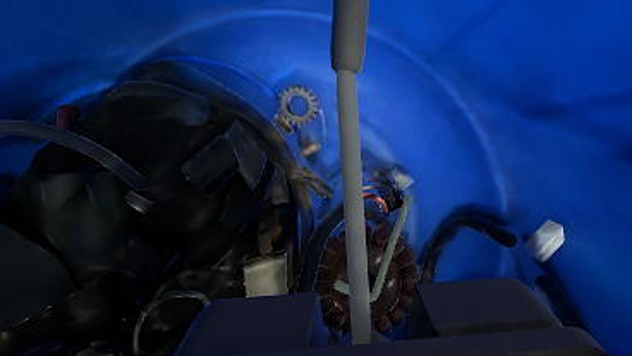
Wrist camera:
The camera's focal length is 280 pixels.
Q1. Find the left/right offset of the metal gear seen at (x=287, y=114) relative to the tips of the gripper. Give it in cm. No need to be exact. Format: JSON Positive means right.
A1. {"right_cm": -6}

Q2. Estimate how much forward motion is left before the fingertips draw level with the bent rod seen at (x=378, y=284). Give it in cm. No need to be exact. Format: JSON
A2. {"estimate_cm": 11}

Q3. Within 3.2cm, is the end effector aimed at the bent rod seen at (x=378, y=284)? Format: JSON
A3. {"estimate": false}

